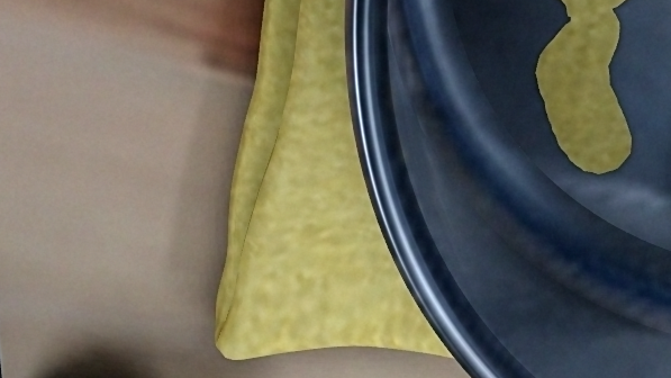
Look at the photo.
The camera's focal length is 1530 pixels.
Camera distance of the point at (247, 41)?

around 14.2 centimetres

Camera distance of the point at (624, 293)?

around 14.7 centimetres

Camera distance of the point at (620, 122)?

around 14.0 centimetres

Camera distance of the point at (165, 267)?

around 15.3 centimetres

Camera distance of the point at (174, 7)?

around 14.0 centimetres

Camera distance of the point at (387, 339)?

around 15.2 centimetres

